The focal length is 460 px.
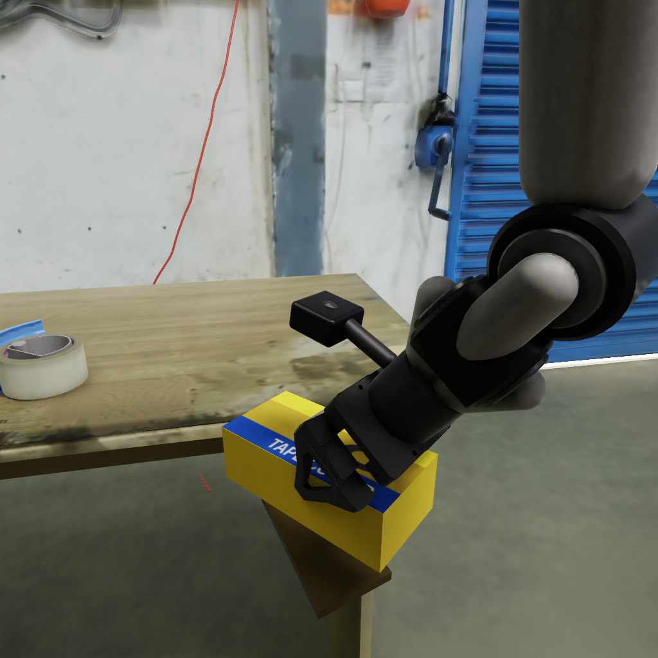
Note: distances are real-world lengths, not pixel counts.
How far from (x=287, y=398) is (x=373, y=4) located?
157.5 centimetres

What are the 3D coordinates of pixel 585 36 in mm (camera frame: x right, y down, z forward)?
(90, -102, 162)

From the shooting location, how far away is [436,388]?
0.29 metres

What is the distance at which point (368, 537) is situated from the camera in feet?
1.09

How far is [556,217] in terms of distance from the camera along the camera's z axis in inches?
7.57

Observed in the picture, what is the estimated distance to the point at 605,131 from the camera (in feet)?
0.56

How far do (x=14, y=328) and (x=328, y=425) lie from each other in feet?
1.71

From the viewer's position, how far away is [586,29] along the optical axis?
0.16m

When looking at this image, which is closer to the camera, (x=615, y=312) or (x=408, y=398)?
(x=615, y=312)

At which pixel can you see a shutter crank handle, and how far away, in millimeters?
[427, 154], 1693 millimeters

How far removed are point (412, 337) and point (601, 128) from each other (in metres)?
0.12

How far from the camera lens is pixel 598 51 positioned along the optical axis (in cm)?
16.2

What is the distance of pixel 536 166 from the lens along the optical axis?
19.3cm

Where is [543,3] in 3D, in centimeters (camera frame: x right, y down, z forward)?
(7.8, -11.8, 16.7)

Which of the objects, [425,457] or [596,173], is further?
[425,457]

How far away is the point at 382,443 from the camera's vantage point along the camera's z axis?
30.2 cm

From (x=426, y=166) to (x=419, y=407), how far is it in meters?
1.65

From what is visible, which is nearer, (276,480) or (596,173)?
(596,173)
